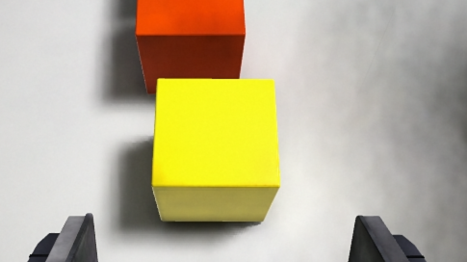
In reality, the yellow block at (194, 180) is 4.9 cm wide.
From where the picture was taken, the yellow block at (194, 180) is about 17.2 cm away.
